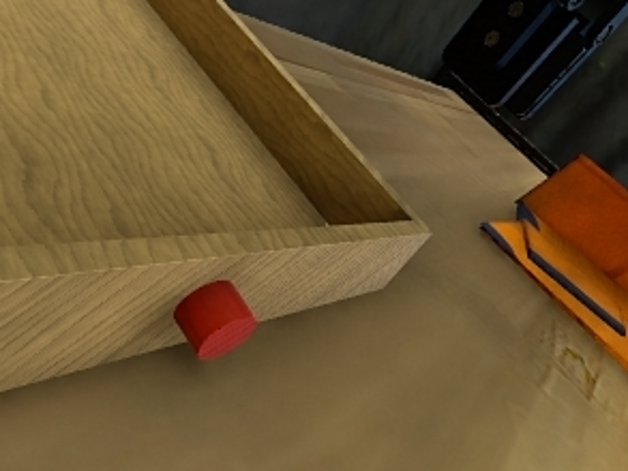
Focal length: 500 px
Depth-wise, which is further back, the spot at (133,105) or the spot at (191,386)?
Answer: The spot at (133,105).
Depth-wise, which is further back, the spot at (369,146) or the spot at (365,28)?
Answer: The spot at (365,28).
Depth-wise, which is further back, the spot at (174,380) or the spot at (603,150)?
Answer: The spot at (603,150).
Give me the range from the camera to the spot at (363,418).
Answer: 170 mm.
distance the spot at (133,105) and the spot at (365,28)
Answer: 774 mm.
